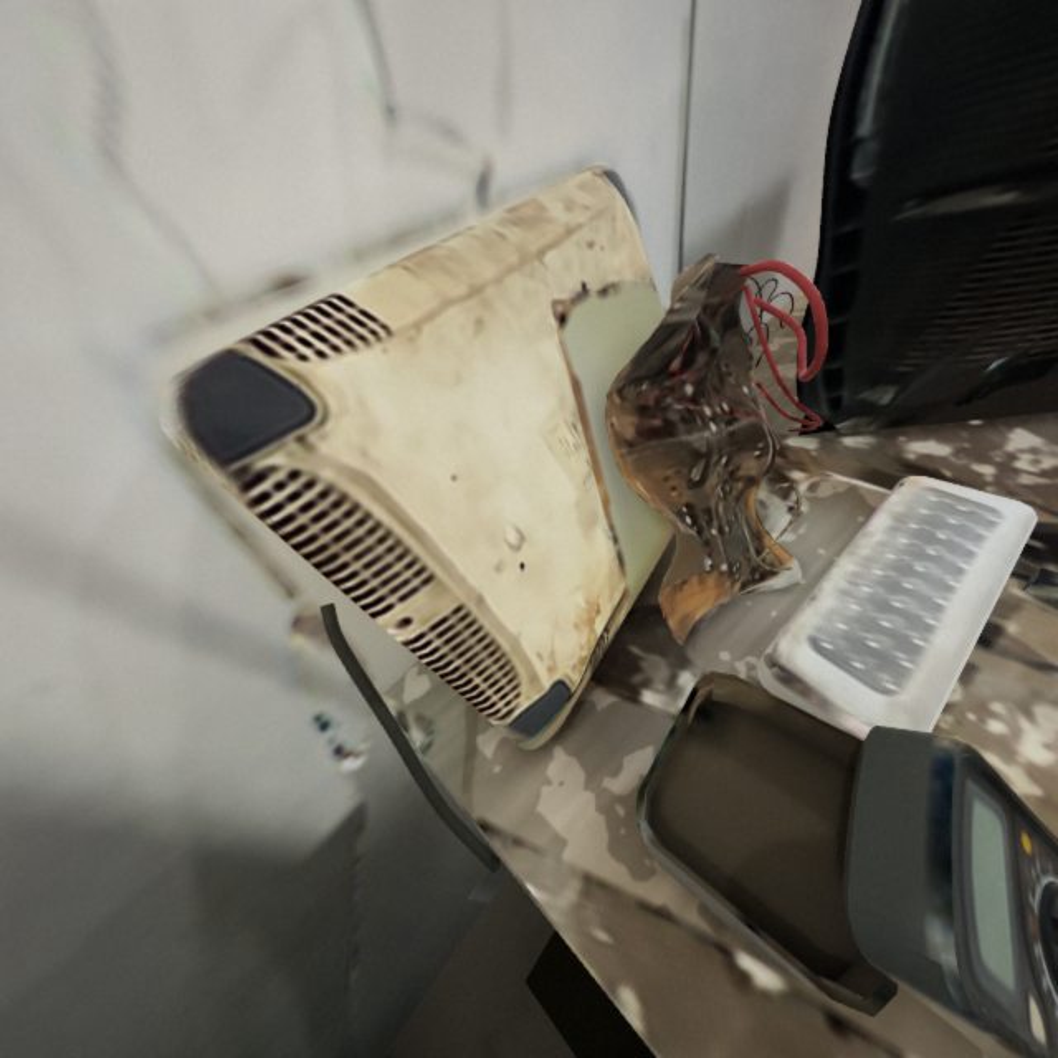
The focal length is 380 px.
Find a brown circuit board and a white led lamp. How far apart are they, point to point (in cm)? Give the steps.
Brown circuit board: at (688, 443), depth ≈ 27.2 cm
White led lamp: at (939, 557), depth ≈ 27.4 cm
Difference in the image plane ≈ 20.0 cm
Depth difference = 27.4 − 27.2 = 0.2 cm
Straight-line distance = √(difference in the image plane² + depth difference²) = √(20.0² + 0.2²) = 20.0 cm
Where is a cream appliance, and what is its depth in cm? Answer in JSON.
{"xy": [485, 574], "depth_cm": 21.5}
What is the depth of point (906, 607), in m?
0.254
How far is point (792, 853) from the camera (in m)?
0.168
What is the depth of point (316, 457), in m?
0.167
